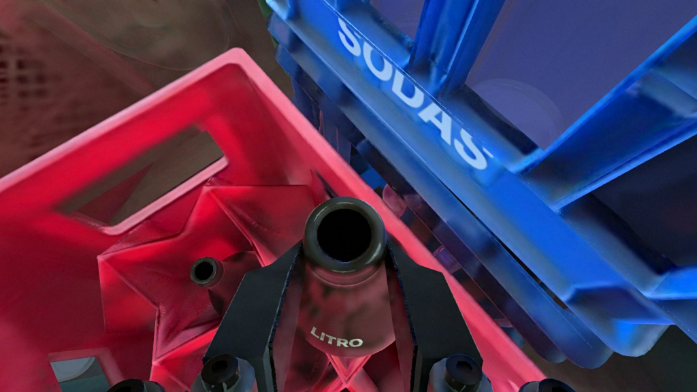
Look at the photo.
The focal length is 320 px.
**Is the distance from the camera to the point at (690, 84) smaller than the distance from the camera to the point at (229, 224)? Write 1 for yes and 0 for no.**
1

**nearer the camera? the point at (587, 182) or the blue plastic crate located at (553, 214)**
The point at (587, 182).

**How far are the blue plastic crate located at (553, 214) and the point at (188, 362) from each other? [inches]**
Approximately 11.6 inches.

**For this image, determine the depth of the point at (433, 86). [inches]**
Approximately 7.4 inches.

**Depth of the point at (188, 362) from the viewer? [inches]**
Approximately 10.4 inches.

